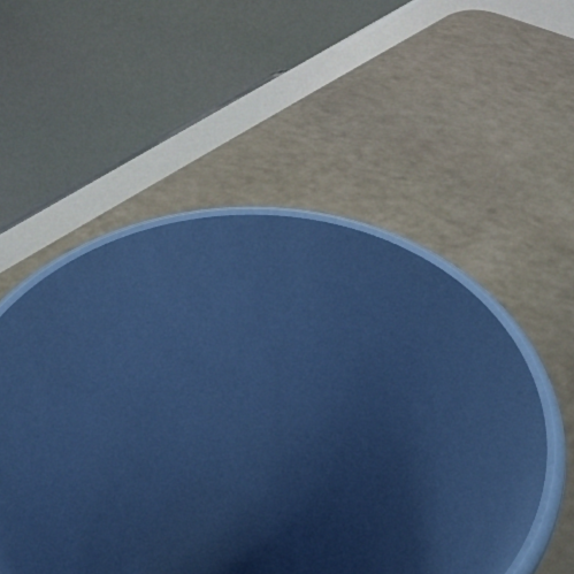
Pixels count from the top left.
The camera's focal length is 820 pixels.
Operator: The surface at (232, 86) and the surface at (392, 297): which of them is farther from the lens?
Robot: the surface at (232, 86)
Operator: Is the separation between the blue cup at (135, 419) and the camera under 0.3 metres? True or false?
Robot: true
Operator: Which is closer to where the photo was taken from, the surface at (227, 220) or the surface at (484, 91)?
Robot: the surface at (227, 220)
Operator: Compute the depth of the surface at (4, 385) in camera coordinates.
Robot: 0.119 metres
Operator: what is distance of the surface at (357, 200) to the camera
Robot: 0.326 metres
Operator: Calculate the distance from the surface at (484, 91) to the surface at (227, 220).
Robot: 0.288 metres
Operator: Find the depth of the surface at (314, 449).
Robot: 0.164 metres
